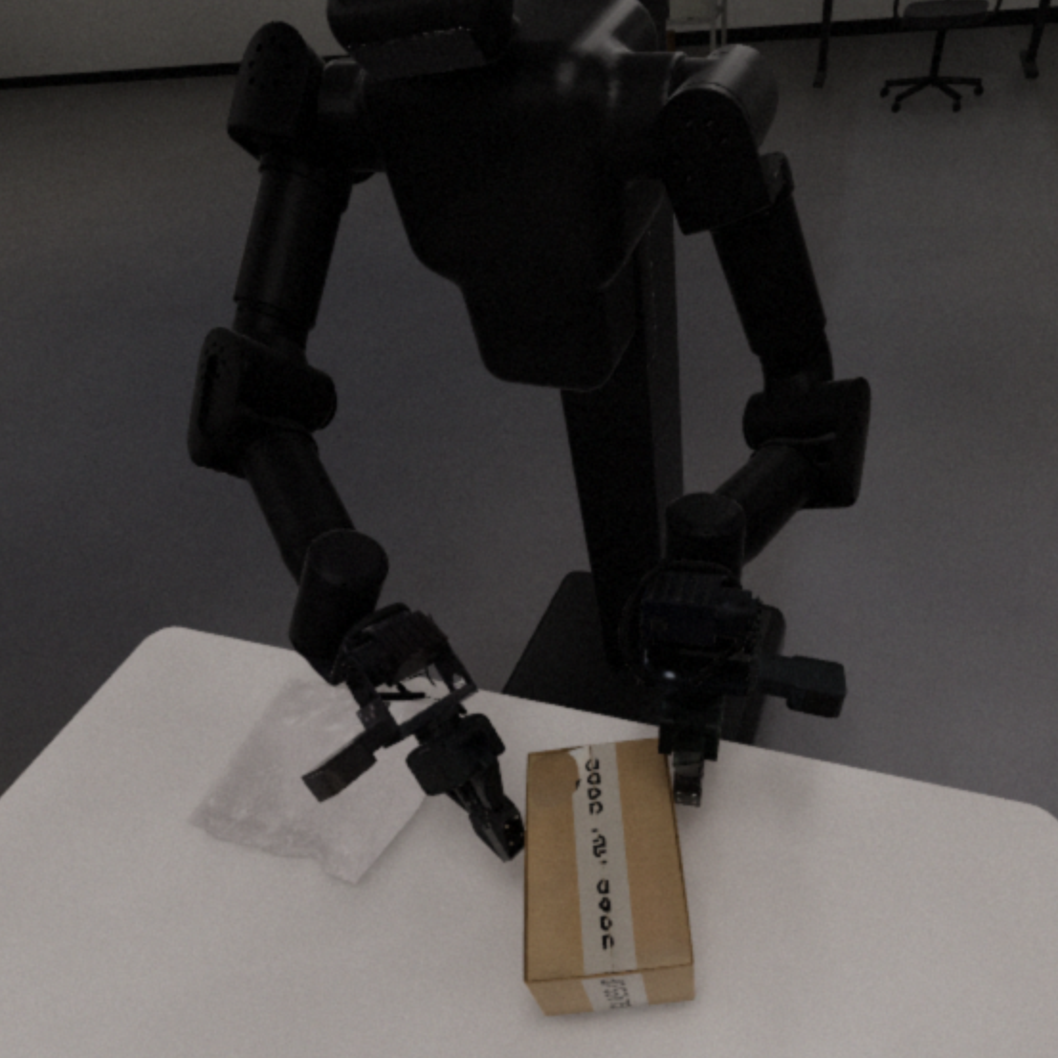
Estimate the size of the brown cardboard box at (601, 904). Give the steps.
Real size ~ 23.9 cm
Edges: (584, 746), (613, 1009)
Size in the image = sqrt((613 - 584)**2 + (1009 - 746)**2) = 265 px
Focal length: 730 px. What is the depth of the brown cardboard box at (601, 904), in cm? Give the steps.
Distance = focal length * real size / size in the image = 730 * 23.9 / 265 = 65.8 cm
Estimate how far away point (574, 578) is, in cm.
186.1
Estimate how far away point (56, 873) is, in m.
0.83
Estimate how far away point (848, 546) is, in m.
2.19
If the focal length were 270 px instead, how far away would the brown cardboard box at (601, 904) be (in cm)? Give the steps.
Distance = focal length * real size / size in the image = 270 * 23.9 / 265 = 24.4 cm
